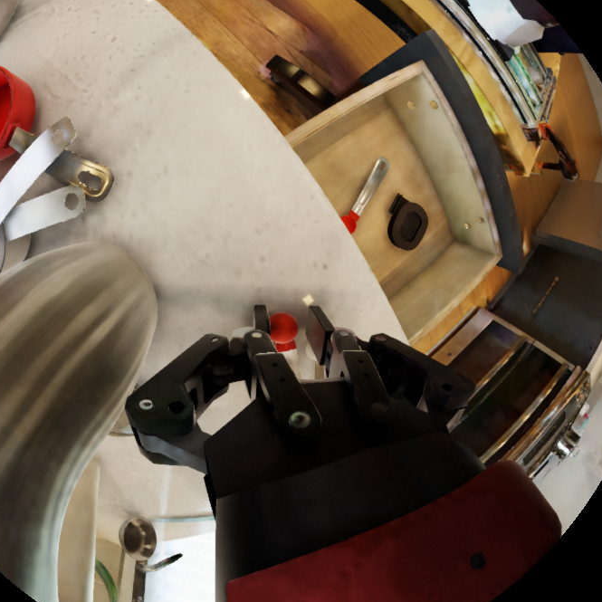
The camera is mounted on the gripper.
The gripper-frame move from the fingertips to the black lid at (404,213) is 7in to the right, 2in up and 6in forward.
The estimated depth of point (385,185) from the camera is 12in.
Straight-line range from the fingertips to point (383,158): 10in.
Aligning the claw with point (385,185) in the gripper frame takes 6in to the right and 4in up.
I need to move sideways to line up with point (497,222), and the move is 11in to the right.
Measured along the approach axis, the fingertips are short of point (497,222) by 3in.
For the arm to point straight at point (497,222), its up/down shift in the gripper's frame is 3in up.
